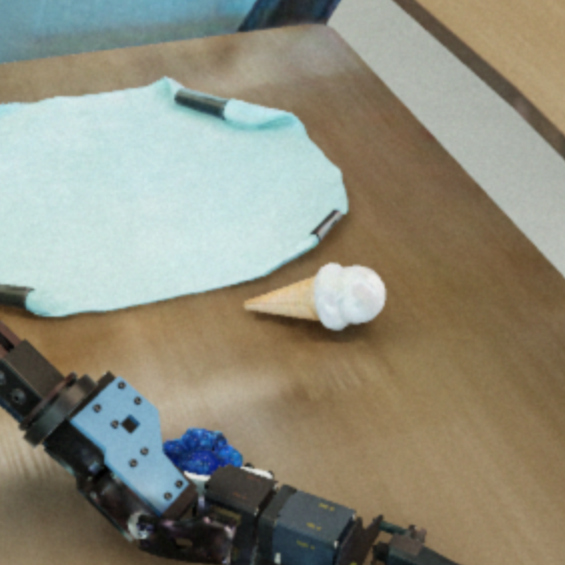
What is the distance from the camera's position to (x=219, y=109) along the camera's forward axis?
1.153 meters

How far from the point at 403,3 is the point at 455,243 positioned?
19.7 cm

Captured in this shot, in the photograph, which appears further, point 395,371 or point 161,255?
point 161,255

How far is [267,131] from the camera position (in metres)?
1.142

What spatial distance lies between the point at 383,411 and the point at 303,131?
35.7 centimetres

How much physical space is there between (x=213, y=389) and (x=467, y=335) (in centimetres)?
17.4

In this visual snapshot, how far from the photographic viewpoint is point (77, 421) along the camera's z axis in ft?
2.356

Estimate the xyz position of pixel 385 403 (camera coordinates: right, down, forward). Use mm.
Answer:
(63, 75, 853)

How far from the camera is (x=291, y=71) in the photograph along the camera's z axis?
124.2 centimetres

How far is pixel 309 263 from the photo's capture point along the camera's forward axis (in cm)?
98.4

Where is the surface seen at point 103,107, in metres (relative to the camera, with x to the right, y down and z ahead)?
(-0.149, -0.146, 1.174)

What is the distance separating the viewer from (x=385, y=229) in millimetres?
1022

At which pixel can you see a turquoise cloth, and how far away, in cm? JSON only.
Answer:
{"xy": [39, 215], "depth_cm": 103.0}

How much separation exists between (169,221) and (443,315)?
0.730 ft

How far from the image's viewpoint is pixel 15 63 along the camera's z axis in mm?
1254

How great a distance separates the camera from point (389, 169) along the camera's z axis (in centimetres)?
109.6
